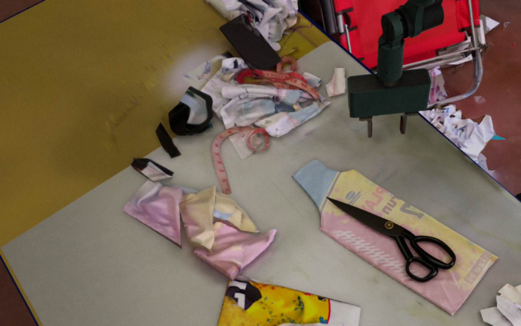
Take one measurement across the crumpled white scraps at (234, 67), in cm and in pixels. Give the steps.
Physical span ≈ 5.1 cm
Endpoints: (232, 79), (236, 57)
Span in pixels = √((236 − 232)² + (79 − 57)²) = 22 px
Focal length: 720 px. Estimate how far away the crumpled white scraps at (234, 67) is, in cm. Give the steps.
Distance = focal length × physical span ÷ span in pixels = 720 × 5.1 ÷ 22 = 166.9 cm
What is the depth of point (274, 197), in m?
1.488
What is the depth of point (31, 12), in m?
1.922
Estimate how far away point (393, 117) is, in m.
1.578
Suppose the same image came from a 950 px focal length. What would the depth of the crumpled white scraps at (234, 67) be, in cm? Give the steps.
Distance = focal length × physical span ÷ span in pixels = 950 × 5.1 ÷ 22 = 220.2 cm
